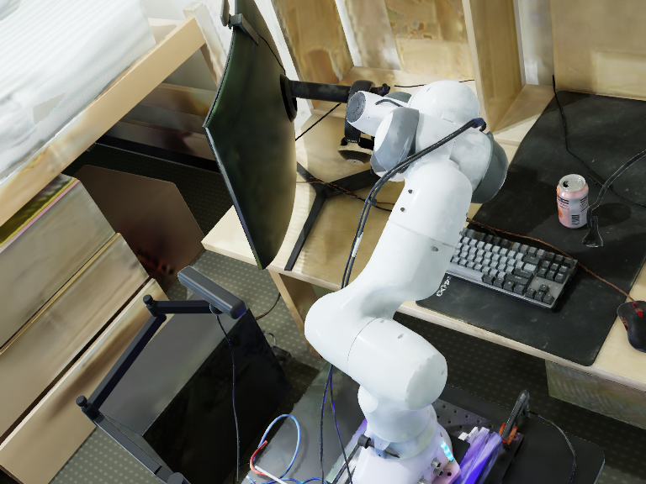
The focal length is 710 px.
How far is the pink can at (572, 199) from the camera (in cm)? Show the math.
True size ≈ 12.4 cm
Endpoints: (572, 174), (572, 228)
Size in pixels = 228 − 174 = 54 px
Distance from the camera = focal length × true size / size in pixels = 710 × 12.4 / 54 = 163.0 cm
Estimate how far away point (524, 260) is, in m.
1.543
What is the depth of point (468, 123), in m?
1.065
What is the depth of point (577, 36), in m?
1.802
